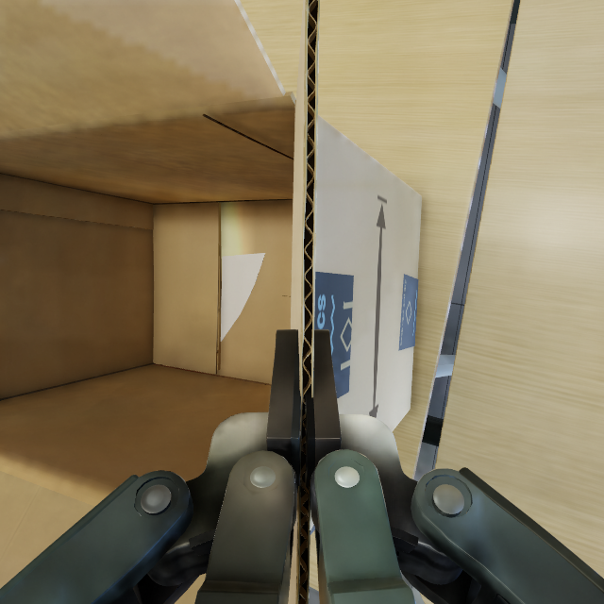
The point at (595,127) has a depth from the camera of 371 millimetres.
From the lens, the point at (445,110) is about 420 millimetres away.
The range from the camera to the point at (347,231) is 254 millimetres.
